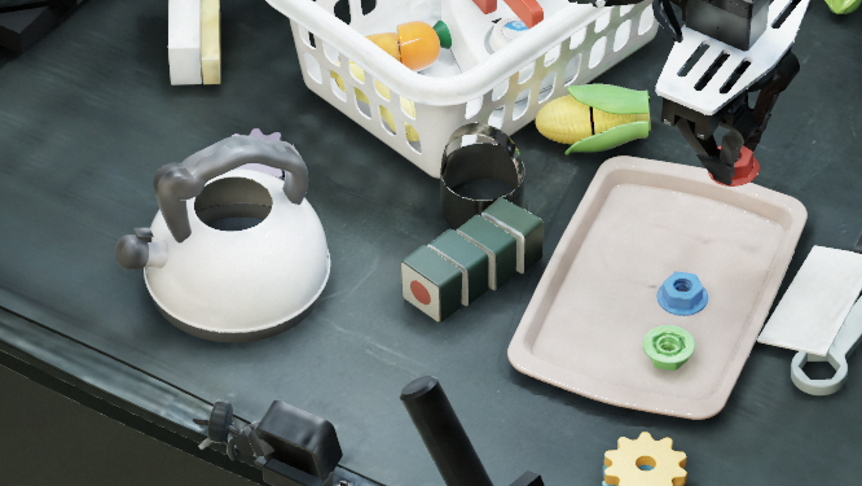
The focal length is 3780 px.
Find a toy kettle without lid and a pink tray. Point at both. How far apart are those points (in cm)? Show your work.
Toy kettle without lid: pixel (221, 255), depth ~ 247.5 cm
Pink tray: pixel (603, 250), depth ~ 256.5 cm
Gap in the image plane ~ 25.3 cm
Depth gap = 256.5 - 247.5 = 9.0 cm
Straight-line distance = sqrt(gap in the image plane**2 + depth gap**2) = sqrt(25.3**2 + 9.0**2) = 26.9 cm
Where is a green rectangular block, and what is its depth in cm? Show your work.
Location: (456, 248)
Edges: (446, 230), (483, 293)
Apparent size = sqrt((483 - 446)**2 + (293 - 230)**2) = 73 px
True size ~ 4.9 cm
Depth = focal length * true size / apparent size = 3780 * 4.9 / 73 = 253.7 cm
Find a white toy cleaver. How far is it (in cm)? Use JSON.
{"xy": [823, 300], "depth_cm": 252.2}
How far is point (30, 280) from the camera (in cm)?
254.8
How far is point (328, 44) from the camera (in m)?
2.68
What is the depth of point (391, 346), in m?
2.50
